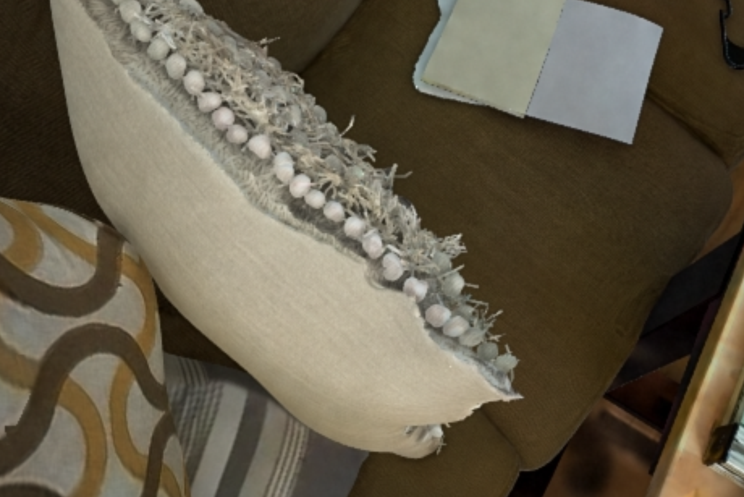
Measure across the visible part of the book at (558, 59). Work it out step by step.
Actual size ≈ 30.2 cm
Endpoints: (446, 23), (646, 88)
Apparent size = sqrt((646 - 446)^2 + (88 - 23)^2) = 210 px
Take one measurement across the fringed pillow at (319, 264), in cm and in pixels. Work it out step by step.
Actual size ≈ 43.3 cm
Endpoints: (50, 3), (472, 413)
Apparent size = sqrt((472 - 50)^2 + (413 - 3)^2) = 588 px
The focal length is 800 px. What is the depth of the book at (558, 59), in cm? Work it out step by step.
Distance from the camera = focal length * actual size / apparent size = 800 * 30.2 / 210 = 115.0 cm
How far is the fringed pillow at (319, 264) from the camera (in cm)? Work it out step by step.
Distance from the camera = focal length * actual size / apparent size = 800 * 43.3 / 588 = 58.9 cm
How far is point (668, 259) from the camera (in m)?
1.11
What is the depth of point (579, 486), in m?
1.45
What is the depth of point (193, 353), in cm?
92.7
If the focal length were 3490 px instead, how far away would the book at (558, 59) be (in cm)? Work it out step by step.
Distance from the camera = focal length * actual size / apparent size = 3490 * 30.2 / 210 = 501.9 cm
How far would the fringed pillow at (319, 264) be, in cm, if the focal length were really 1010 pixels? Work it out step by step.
Distance from the camera = focal length * actual size / apparent size = 1010 * 43.3 / 588 = 74.4 cm
